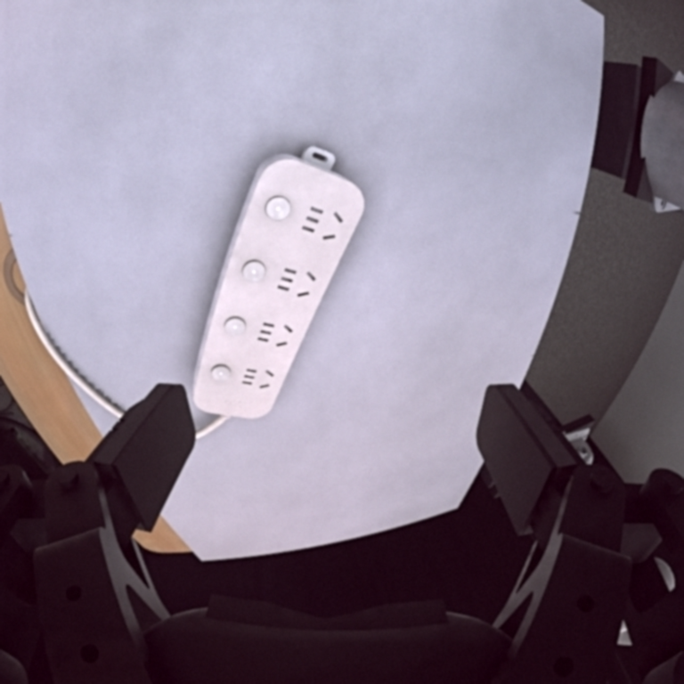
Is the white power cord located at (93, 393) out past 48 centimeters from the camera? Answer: no
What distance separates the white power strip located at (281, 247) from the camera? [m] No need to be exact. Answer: 0.20 meters
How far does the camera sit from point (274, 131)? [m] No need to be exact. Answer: 0.19 meters
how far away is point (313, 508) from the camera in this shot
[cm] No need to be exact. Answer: 47 centimeters
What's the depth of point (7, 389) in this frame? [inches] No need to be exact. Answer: 36 inches
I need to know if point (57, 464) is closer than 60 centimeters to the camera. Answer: no
